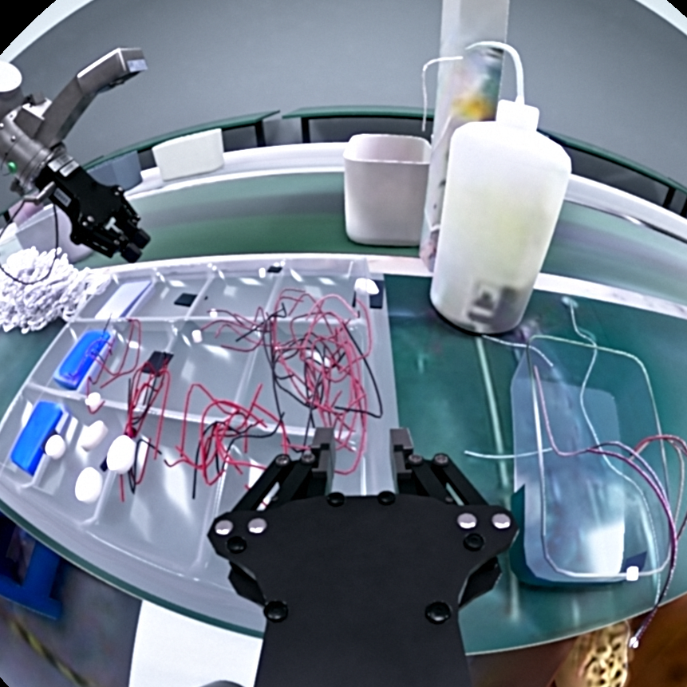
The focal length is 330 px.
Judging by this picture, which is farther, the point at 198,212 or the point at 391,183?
the point at 198,212

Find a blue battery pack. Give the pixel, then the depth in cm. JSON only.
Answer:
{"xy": [33, 430], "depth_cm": 20.0}

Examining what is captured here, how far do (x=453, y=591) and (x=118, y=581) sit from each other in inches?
8.67

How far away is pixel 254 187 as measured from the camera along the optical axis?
2.080ft

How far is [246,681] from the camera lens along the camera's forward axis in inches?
13.82

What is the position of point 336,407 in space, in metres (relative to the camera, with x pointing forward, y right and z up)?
(0.190, -0.004, -0.037)

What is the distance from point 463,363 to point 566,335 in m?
0.133

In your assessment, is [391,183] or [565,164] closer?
[565,164]

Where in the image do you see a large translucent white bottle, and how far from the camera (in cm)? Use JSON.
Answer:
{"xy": [495, 243], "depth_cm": 22.0}

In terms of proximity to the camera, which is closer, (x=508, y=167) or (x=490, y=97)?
(x=508, y=167)

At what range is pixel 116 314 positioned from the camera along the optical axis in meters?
0.306

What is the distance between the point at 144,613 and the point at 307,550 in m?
0.737

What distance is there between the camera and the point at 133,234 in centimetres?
29.9

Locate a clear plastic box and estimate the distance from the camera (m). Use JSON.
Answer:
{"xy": [565, 546], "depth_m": 0.147}

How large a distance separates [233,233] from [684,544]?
0.646m

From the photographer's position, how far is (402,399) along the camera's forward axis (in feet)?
0.791

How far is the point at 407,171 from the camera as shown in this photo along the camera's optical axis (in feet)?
1.093

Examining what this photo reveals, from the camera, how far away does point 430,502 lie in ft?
0.291

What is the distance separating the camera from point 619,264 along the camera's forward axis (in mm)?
406

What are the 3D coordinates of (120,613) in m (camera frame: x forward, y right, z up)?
(0.579, -0.691, -0.781)
